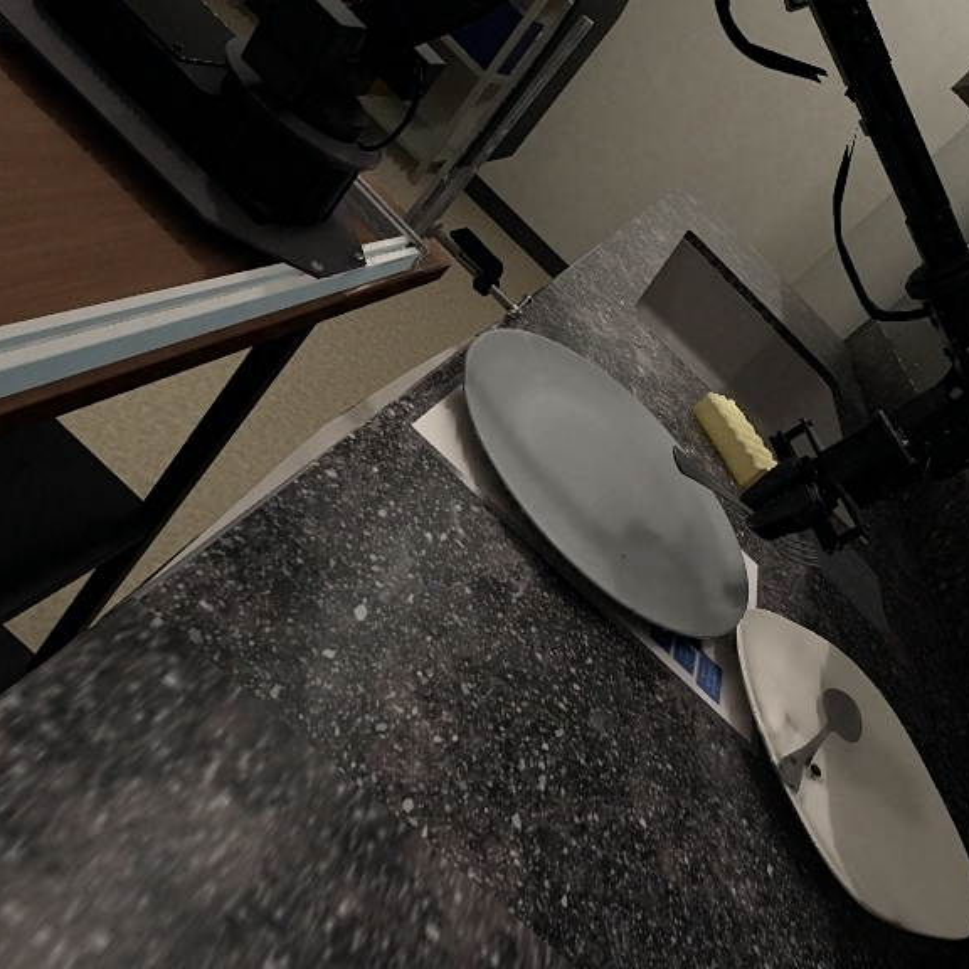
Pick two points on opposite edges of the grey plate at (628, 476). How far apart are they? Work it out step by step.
Real size ≈ 25.9 cm
Edge pixels: (476, 338), (734, 628)
Size in pixels = sqrt((734 - 476)^2 + (628 - 338)^2) = 388 px
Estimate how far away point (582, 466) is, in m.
0.532
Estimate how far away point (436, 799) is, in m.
0.289
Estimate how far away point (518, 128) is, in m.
0.655
